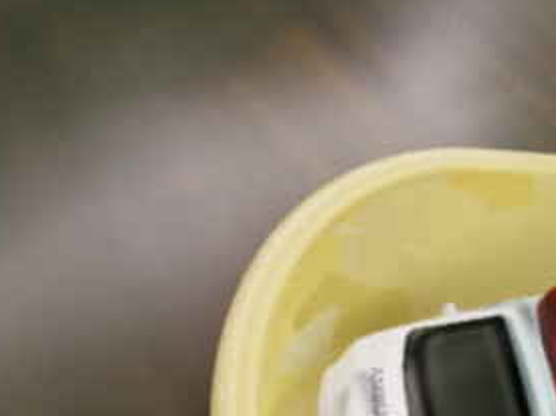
Prompt: In terms of distance from the camera, does the spot at (106, 39) exceed the spot at (160, 285)? Reply YES or NO.
Response: YES

Prompt: Can you tell if the spot at (245, 148) is more than 110 millimeters away from the camera? Reply YES or NO.
Response: YES

Prompt: Give the depth of the spot at (106, 330) relative to the camera.
Response: approx. 155 millimeters

Prompt: The spot at (243, 154) is how far from the camera?
Response: approx. 204 millimeters

Prompt: camera to the spot at (116, 269) distance pls
Response: approx. 168 millimeters

